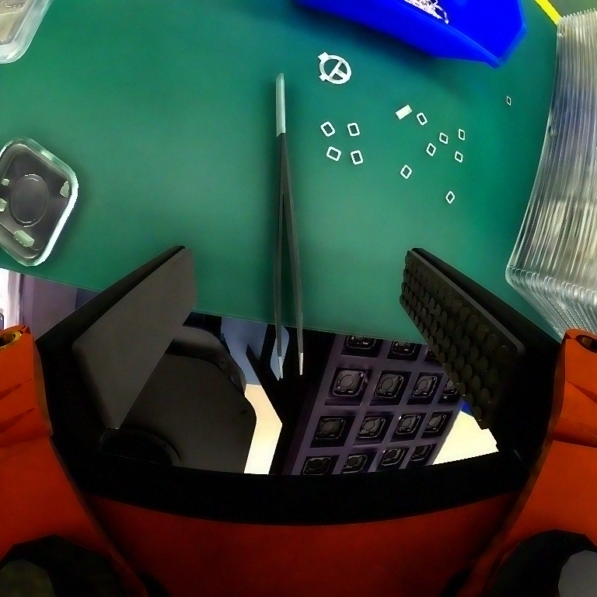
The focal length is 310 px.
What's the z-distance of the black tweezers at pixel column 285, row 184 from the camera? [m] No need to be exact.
0.13 m

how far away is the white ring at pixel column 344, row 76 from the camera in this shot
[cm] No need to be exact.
12 cm

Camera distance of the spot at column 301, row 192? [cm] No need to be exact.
13 cm

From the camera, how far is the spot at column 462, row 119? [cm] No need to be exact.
15 cm

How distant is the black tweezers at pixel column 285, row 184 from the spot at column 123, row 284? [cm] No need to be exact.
8 cm

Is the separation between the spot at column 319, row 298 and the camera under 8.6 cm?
No

